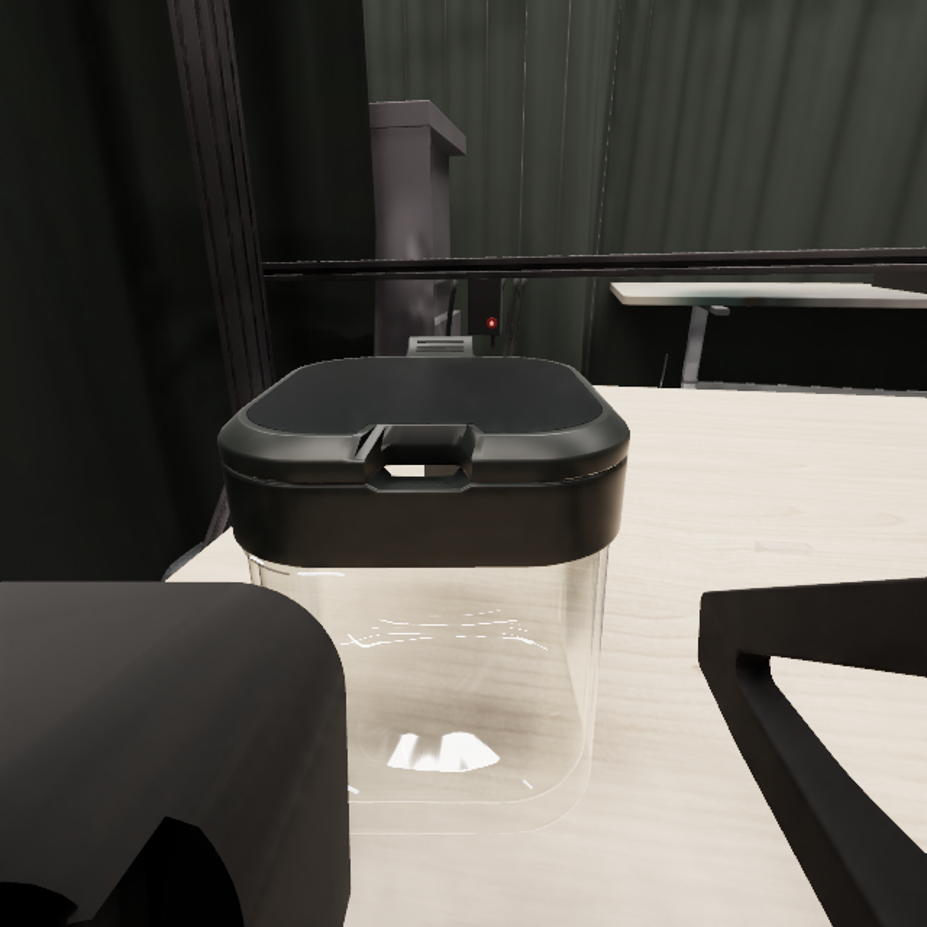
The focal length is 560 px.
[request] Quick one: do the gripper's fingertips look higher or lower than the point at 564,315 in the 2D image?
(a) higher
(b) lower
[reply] (b)
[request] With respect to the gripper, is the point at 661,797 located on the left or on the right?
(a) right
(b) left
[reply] (a)
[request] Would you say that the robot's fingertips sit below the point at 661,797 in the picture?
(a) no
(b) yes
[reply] (a)
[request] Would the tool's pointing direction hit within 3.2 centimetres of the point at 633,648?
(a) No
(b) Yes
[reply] (a)
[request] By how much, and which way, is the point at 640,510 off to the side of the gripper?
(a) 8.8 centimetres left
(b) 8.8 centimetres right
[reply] (b)
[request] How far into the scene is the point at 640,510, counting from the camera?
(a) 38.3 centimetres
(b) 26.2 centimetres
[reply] (b)
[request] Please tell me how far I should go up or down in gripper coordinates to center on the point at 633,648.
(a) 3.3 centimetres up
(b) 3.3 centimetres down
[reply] (b)
